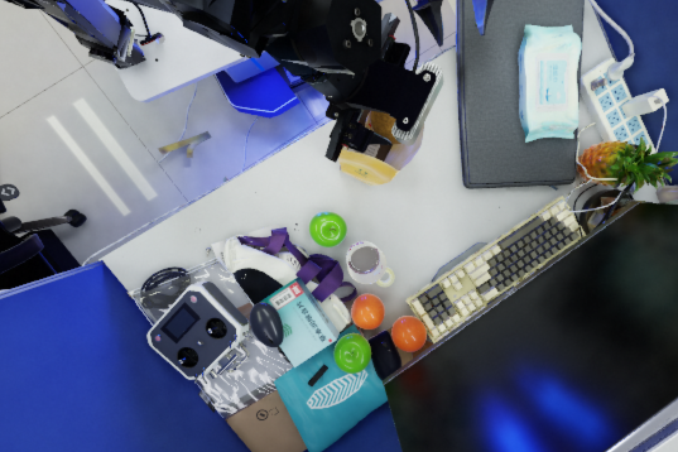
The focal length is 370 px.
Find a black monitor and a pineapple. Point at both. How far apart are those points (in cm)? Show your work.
Black monitor: at (541, 403), depth ≈ 44.6 cm
Pineapple: at (629, 168), depth ≈ 73.3 cm
Difference across the image ≈ 45.5 cm
Depth difference = 73.3 - 44.6 = 28.7 cm
Straight-line distance = √(difference across the image² + depth difference²) = √(45.5² + 28.7²) = 53.8 cm
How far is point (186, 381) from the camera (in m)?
0.761
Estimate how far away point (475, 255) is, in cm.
83.3
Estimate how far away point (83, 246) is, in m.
1.408
